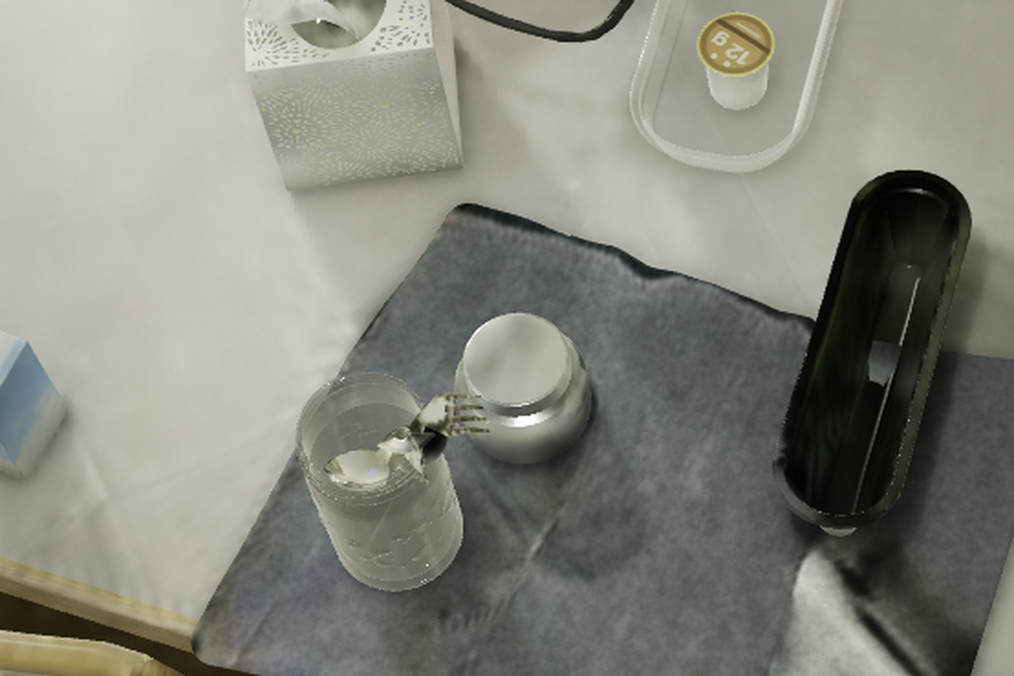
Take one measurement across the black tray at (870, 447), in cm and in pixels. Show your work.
True size ≈ 7.3 cm
Opposite edges: (810, 334), (935, 368)
Apparent size = √((935 - 810)² + (368 - 334)²) = 130 px
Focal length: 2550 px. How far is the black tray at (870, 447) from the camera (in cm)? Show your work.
Distance = focal length · true size / apparent size = 2550 · 7.3 / 130 = 143.2 cm
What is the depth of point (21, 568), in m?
1.508
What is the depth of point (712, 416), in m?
1.506
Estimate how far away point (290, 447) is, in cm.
152.9
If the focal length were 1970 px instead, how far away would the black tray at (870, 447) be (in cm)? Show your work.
Distance = focal length · true size / apparent size = 1970 · 7.3 / 130 = 110.6 cm
